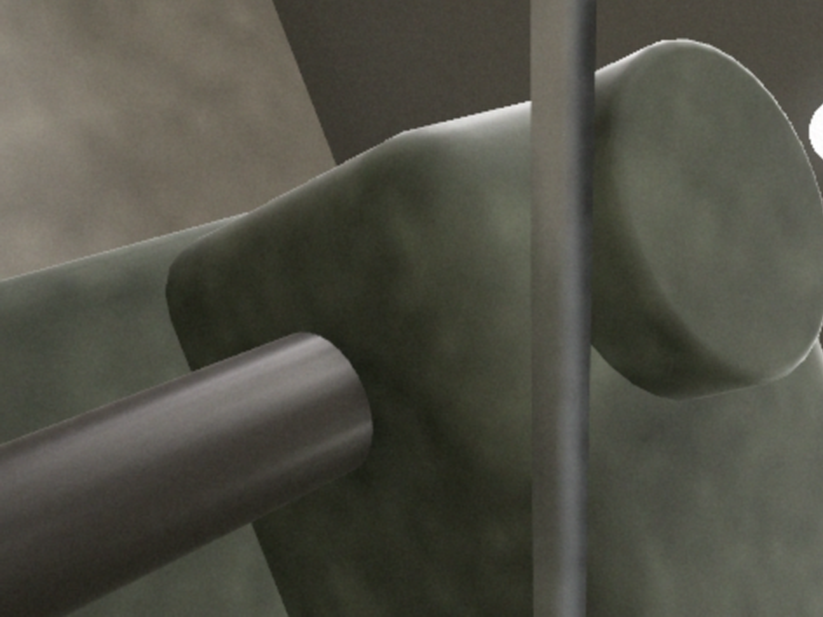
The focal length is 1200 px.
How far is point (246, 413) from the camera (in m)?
0.54
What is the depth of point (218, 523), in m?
0.53
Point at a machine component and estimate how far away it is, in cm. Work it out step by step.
Location: (299, 406)
Opposite edges: (140, 392), (200, 548)
Apparent span = √((200 - 140)² + (548 - 392)²) = 167 px
Physical span ≈ 7.4 cm
Distance from the camera = focal length × physical span / apparent span = 1200 × 7.4 / 167 = 53.2 cm
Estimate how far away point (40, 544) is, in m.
0.46
